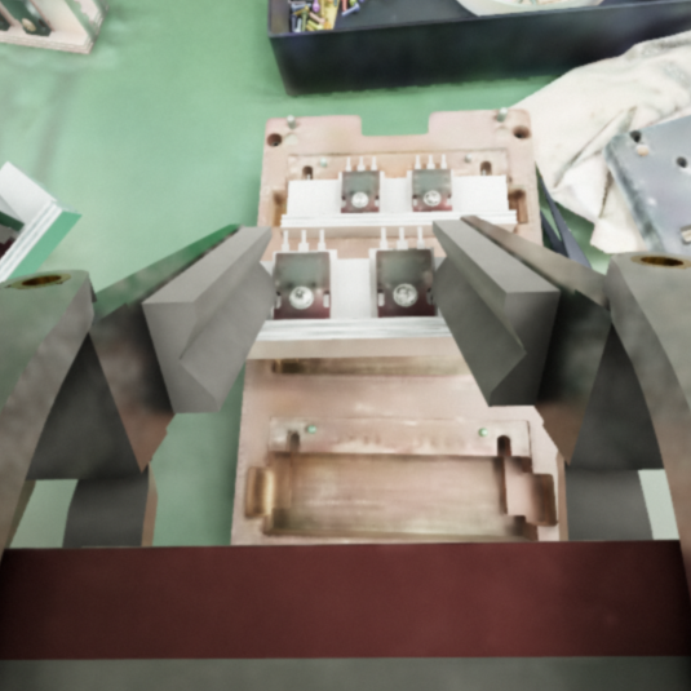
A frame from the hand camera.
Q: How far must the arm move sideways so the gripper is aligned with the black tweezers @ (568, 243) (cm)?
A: right by 10.2 cm
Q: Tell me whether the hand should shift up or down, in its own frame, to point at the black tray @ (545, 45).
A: up
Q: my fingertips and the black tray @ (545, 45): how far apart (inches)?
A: about 7.5 in
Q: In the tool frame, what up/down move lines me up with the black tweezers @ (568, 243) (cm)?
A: down by 1.2 cm
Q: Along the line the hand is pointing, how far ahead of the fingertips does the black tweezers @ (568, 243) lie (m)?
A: about 0.078 m
